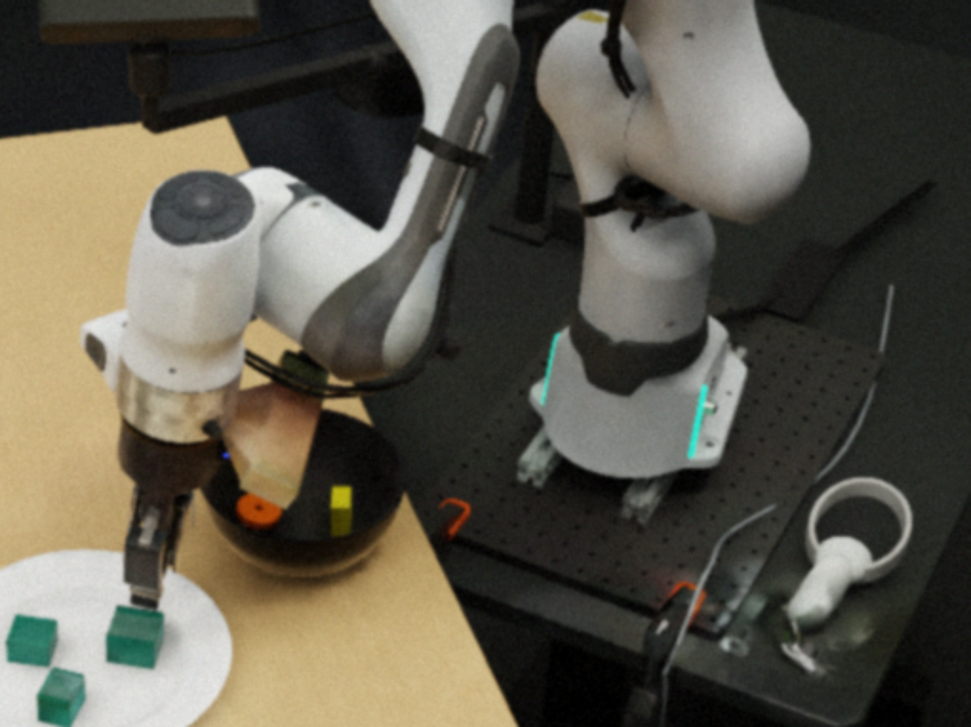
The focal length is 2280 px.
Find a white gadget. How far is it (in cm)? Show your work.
Location: (823, 581)
Edge pixels: (805, 546), (894, 567)
Span in the image = sqrt((894 - 805)^2 + (567 - 546)^2) = 91 px
True span ≈ 8.1 cm
Distance from the camera = focal length * true span / span in the image = 2280 * 8.1 / 91 = 202.9 cm
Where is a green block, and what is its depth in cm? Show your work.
Location: (69, 697)
Edge pixels: (54, 724), (67, 670)
Span in the image = sqrt((67 - 54)^2 + (724 - 670)^2) = 56 px
True span ≈ 4.3 cm
Distance from the camera = focal length * true span / span in the image = 2280 * 4.3 / 56 = 175.1 cm
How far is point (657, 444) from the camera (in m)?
2.04
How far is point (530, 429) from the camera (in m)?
2.17
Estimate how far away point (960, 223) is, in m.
2.46
